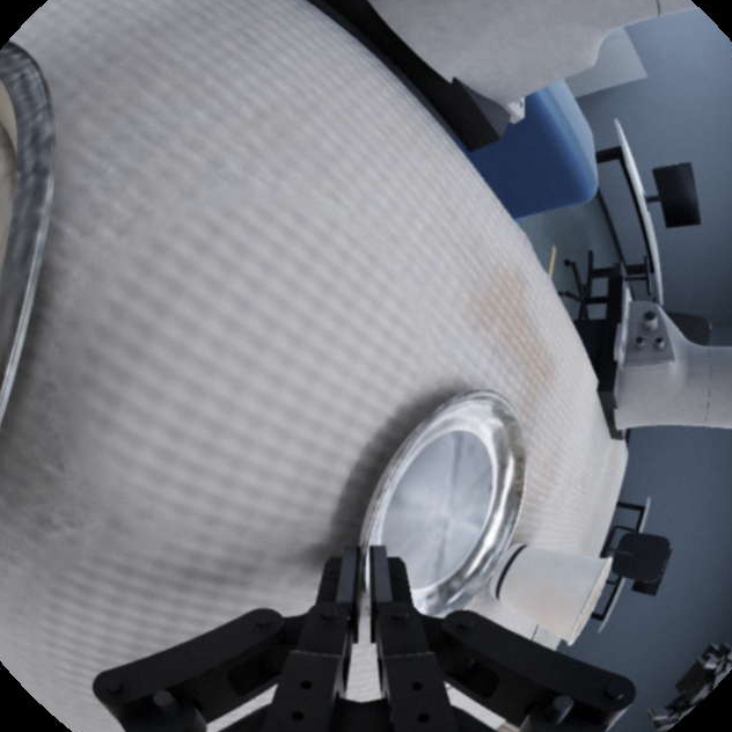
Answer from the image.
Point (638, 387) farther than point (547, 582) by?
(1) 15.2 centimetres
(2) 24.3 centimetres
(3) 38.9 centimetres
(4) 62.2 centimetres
1
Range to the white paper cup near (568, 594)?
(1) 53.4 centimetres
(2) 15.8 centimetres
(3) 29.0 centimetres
2
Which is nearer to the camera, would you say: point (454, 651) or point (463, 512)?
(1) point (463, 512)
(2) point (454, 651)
2
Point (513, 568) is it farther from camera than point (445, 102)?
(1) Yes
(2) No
1
